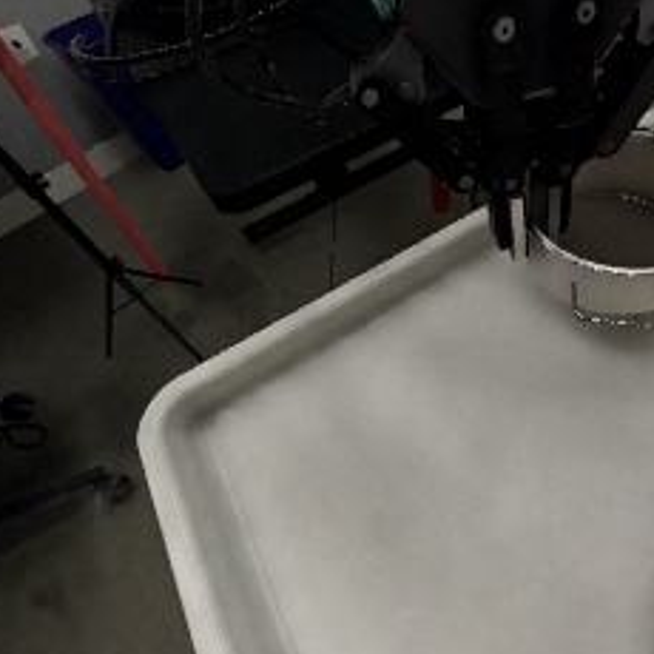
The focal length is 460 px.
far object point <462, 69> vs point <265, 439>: point <265, 439>
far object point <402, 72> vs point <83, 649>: point <83, 649>
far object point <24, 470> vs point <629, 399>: point <24, 470>
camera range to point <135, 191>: 1877 mm
